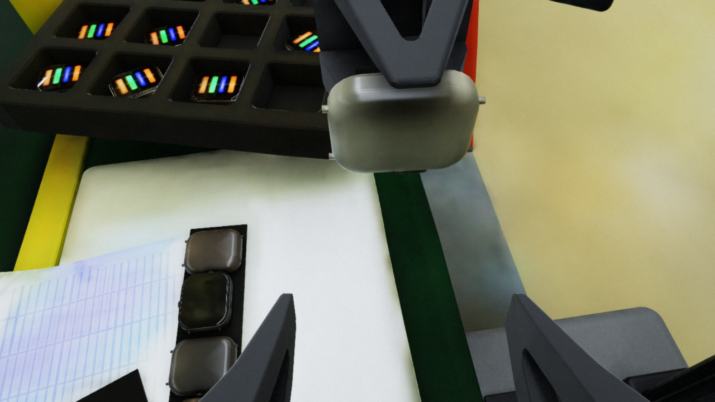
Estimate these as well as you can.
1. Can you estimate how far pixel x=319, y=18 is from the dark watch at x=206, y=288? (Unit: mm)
about 260 millimeters
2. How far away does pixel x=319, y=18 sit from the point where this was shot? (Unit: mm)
about 203 millimeters
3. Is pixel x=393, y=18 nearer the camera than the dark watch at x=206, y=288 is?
yep
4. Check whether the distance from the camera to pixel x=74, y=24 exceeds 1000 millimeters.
nope
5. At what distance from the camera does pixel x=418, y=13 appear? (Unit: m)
about 0.228 meters
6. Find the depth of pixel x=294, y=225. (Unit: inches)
about 17.2 inches
